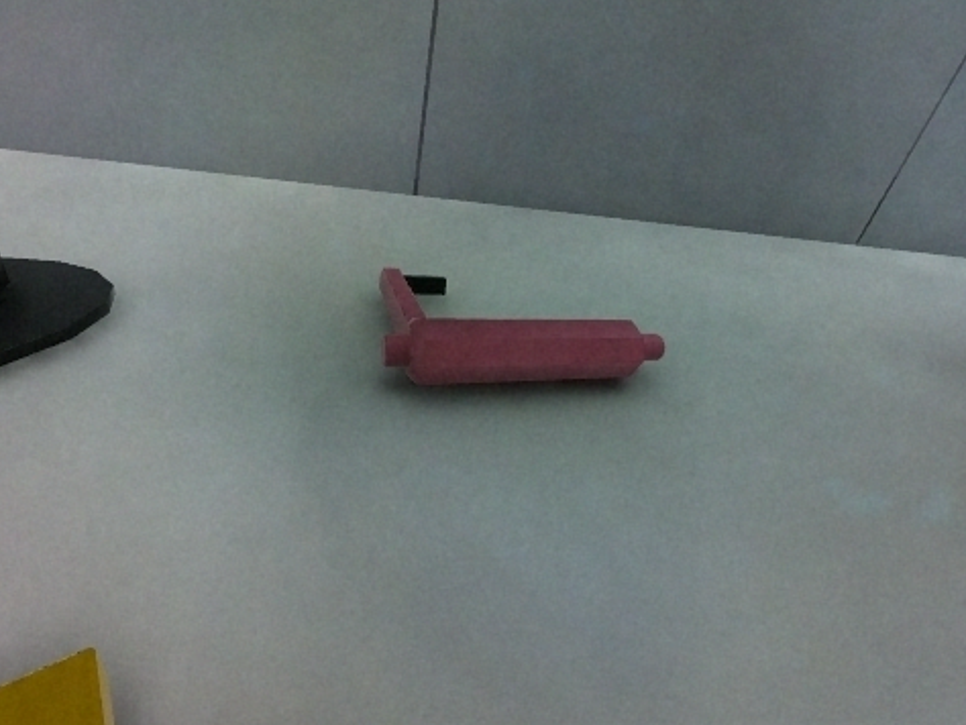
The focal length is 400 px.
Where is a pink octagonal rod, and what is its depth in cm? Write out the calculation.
Pixel: (575, 357)
Endpoints: (393, 324), (635, 368)
Span in pixels = √((635 − 393)² + (368 − 324)²) = 246 px
Physical span ≈ 5.0 cm
Depth = focal length × physical span ÷ span in pixels = 400 × 5.0 ÷ 246 = 8.1 cm
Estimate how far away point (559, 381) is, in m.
0.084
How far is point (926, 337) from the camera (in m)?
0.144
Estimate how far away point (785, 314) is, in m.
0.147
